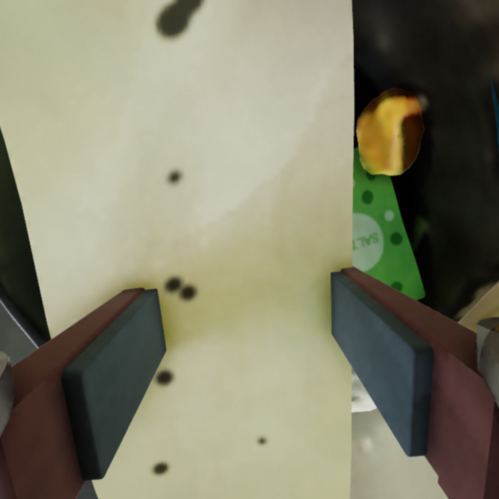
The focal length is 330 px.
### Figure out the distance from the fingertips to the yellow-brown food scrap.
6 inches

